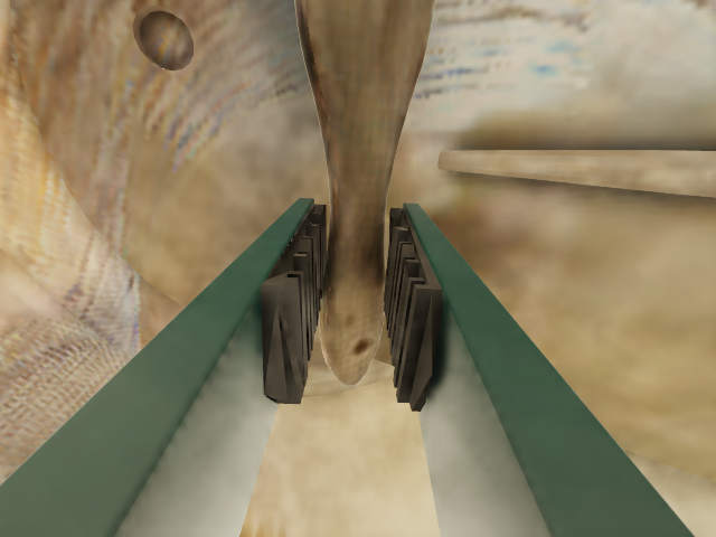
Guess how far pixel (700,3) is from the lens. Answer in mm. Approx. 61 mm
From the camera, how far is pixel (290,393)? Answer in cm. Approx. 4.6 cm
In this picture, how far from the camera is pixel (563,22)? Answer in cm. Approx. 7.2 cm
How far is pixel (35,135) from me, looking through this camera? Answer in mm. Approx. 89 mm
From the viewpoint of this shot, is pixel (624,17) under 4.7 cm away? No
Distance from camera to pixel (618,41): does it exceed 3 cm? Yes
